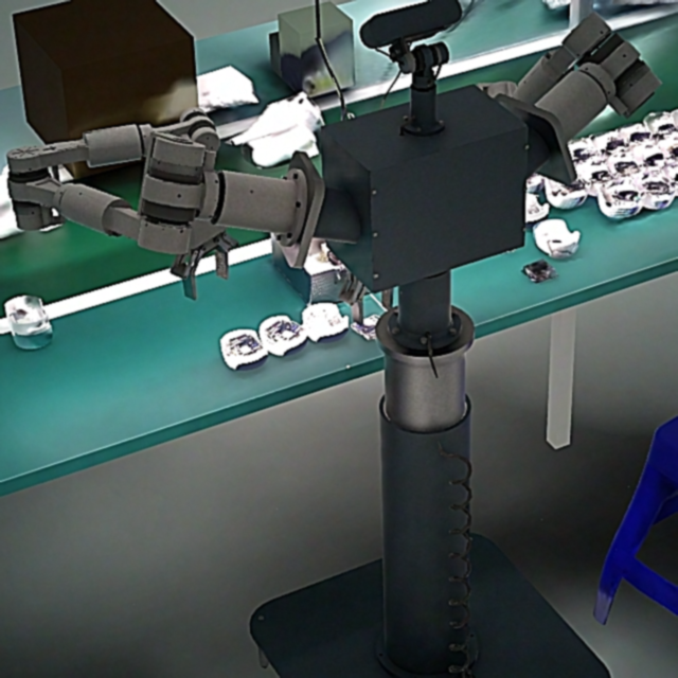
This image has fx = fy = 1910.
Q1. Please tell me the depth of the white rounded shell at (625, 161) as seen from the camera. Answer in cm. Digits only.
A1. 390

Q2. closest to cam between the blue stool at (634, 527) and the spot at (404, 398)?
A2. spot at (404, 398)

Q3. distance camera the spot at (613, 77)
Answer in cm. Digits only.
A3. 306

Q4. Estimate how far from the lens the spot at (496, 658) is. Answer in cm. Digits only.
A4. 350

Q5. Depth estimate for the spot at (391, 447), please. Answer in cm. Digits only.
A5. 319

